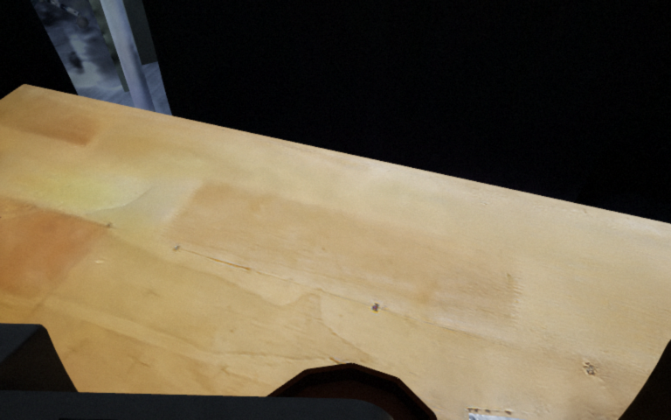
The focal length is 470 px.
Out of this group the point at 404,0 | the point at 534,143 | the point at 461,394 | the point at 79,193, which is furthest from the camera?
the point at 534,143

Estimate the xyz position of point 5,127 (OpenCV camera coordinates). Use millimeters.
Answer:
(-331, -83, 475)

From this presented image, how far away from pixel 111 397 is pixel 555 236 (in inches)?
14.91

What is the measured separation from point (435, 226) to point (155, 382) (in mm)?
230

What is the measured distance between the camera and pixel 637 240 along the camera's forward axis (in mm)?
366

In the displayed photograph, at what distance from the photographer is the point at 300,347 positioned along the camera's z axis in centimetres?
30.8

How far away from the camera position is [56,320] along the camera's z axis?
324 millimetres

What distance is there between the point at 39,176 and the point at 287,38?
40.1 centimetres

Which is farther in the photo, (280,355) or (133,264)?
(133,264)

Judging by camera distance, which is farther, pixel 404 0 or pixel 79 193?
pixel 404 0

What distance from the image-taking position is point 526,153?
25.21 inches

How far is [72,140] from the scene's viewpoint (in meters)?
0.46

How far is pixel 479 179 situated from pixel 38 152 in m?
0.55

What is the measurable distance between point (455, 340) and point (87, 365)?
0.777ft

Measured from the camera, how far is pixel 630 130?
0.64m

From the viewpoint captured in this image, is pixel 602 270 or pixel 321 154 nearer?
pixel 602 270

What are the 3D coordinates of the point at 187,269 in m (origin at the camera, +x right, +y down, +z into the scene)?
(-0.110, 0.044, 0.352)

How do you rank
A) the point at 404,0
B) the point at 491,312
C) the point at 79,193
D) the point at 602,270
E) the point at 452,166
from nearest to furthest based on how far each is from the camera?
the point at 491,312
the point at 602,270
the point at 79,193
the point at 404,0
the point at 452,166

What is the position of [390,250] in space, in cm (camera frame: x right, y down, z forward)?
(4.2, 3.1, 36.2)

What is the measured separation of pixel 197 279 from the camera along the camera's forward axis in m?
0.35

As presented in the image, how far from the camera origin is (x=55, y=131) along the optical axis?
469 mm

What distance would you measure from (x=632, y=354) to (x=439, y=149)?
449mm

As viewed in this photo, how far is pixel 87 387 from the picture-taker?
292 mm
